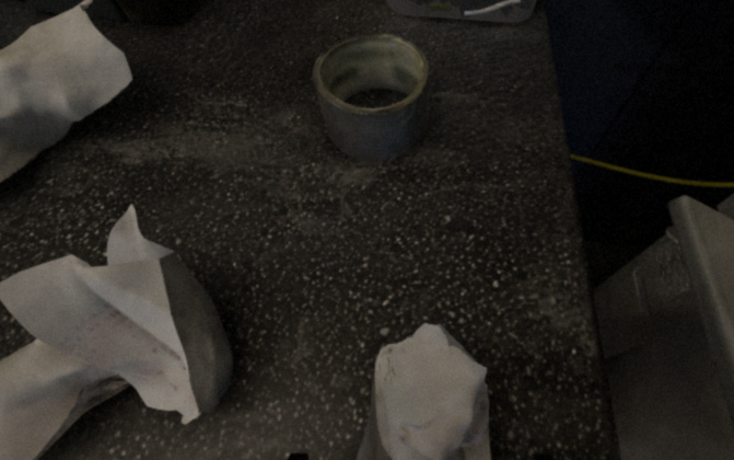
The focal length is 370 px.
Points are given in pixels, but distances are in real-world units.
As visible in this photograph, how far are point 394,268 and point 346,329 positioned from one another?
0.045 metres

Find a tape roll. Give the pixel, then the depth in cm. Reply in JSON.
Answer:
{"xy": [385, 135], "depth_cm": 24.7}

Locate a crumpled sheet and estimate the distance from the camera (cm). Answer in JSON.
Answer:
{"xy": [440, 456], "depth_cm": 14.8}

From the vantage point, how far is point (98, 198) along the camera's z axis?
0.924 feet

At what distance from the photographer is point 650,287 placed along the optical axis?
0.646 metres

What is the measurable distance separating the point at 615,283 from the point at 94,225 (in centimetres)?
90.0

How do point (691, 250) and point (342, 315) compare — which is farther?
point (342, 315)

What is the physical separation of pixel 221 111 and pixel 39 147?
0.416ft

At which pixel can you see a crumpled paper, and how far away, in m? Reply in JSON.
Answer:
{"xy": [176, 319], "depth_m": 0.172}

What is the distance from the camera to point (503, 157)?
26.3 centimetres

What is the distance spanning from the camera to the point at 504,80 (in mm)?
299

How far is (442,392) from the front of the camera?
15.1 centimetres

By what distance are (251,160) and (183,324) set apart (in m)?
0.144

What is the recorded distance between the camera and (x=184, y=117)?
312 mm

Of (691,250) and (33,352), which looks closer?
(691,250)

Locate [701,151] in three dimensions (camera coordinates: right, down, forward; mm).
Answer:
(732, -172, 699)

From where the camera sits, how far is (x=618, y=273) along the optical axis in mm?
768

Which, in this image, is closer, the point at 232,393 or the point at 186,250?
the point at 232,393

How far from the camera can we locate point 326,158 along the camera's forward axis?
27.9 cm

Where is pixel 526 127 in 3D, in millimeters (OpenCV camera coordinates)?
(130, -84, 273)
